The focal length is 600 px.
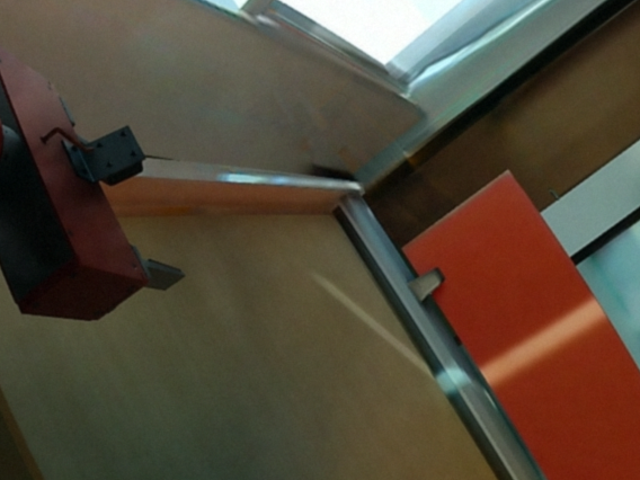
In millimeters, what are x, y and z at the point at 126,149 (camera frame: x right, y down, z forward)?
(-117, -56, 346)

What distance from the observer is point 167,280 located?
425mm

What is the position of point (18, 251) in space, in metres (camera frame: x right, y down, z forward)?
(-0.148, 0.003, 0.268)

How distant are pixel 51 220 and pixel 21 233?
0.062ft

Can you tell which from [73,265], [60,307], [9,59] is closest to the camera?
[73,265]

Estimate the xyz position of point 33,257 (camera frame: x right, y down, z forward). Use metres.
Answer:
(-0.139, 0.006, 0.266)

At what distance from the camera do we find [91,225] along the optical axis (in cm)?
29.9

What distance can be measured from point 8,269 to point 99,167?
0.09 metres

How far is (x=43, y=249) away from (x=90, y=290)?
1.42 inches

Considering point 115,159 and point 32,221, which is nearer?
point 32,221

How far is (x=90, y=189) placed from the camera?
0.33 meters

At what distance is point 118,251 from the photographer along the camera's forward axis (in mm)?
314

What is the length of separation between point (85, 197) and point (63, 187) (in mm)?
21

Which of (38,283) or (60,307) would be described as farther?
(60,307)

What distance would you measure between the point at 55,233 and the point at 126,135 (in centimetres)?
10.4

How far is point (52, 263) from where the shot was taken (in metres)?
0.26

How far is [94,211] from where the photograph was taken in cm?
31.4

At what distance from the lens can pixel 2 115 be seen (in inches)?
11.27

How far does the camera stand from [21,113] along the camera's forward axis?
11.52 inches

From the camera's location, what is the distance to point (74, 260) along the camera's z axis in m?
0.26

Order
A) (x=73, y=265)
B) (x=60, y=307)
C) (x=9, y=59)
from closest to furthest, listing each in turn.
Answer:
1. (x=73, y=265)
2. (x=60, y=307)
3. (x=9, y=59)

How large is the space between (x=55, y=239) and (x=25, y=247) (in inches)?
0.75

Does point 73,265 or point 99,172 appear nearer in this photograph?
point 73,265
